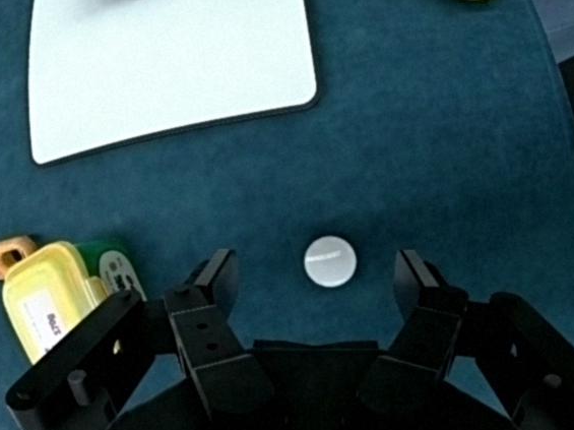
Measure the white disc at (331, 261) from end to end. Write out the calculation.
True size: about 2.9 cm
Edges: (304, 261), (355, 261)
Size in the image = 355 - 304 = 51 px
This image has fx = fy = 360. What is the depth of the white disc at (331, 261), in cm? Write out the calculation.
Distance = focal length * true size / size in the image = 360 * 2.9 / 51 = 20.5 cm
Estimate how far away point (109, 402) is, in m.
0.07
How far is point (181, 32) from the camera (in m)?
0.20
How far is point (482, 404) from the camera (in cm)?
6.2
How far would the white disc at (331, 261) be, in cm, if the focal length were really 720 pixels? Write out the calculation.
Distance = focal length * true size / size in the image = 720 * 2.9 / 51 = 40.9 cm
